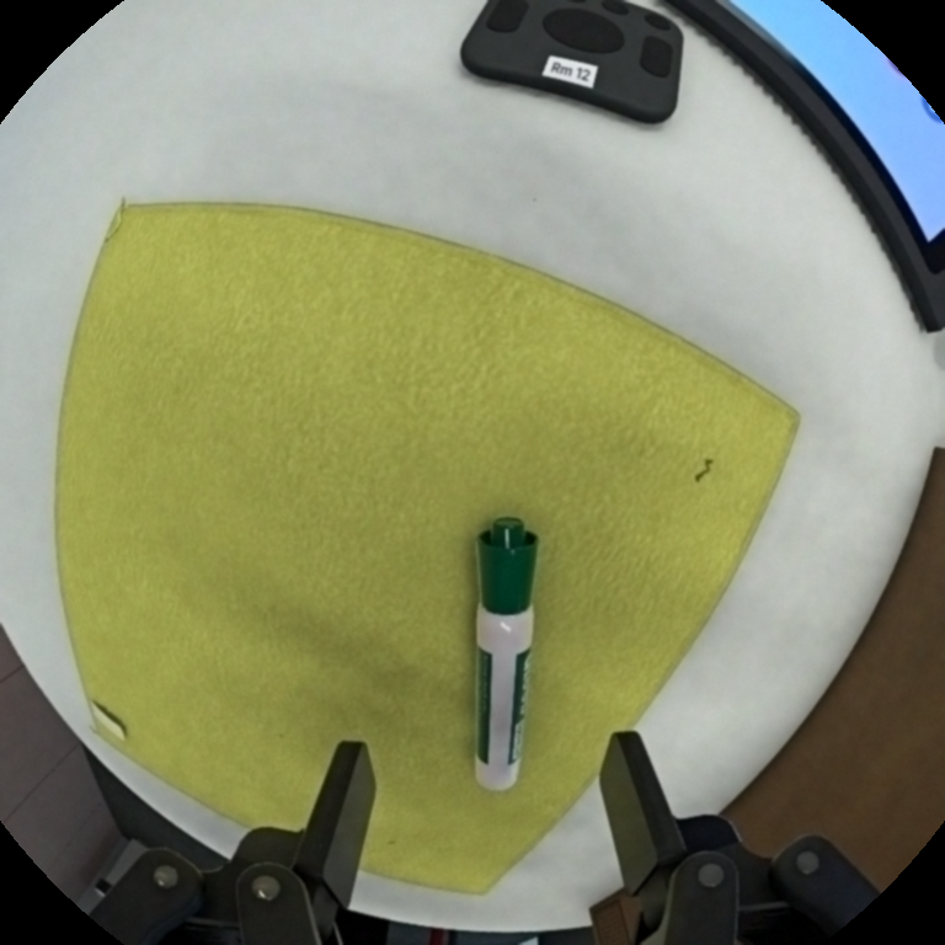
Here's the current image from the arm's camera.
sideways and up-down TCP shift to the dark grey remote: 2.4in right / 9.2in up
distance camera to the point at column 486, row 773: 5.2in
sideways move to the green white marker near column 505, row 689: 0.3in right
